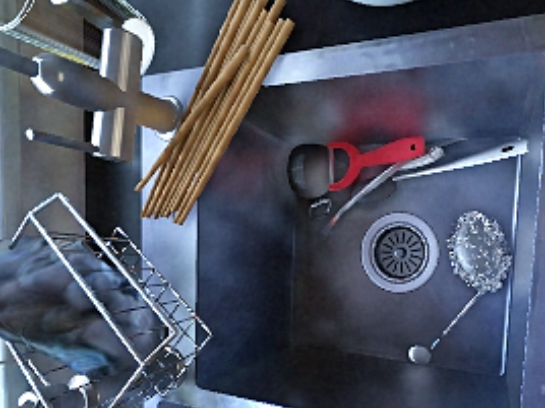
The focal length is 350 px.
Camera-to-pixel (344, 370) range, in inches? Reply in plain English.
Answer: Looking through the camera, pixel (344, 370) is about 15.8 inches away.
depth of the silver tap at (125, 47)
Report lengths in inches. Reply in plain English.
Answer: The silver tap at (125, 47) lies at roughly 15.0 inches from the camera.
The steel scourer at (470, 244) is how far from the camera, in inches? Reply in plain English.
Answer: The z-distance from the camera to the steel scourer at (470, 244) is 14.6 inches.
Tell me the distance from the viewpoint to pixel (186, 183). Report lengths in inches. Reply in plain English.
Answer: In camera coordinates, pixel (186, 183) has a depth of 15.7 inches.
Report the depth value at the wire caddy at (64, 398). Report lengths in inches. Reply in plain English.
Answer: The scene depth at the wire caddy at (64, 398) is 12.2 inches.
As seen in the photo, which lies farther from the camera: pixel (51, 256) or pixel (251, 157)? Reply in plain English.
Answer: Between pixel (51, 256) and pixel (251, 157), the object deeper in the scene is pixel (251, 157).
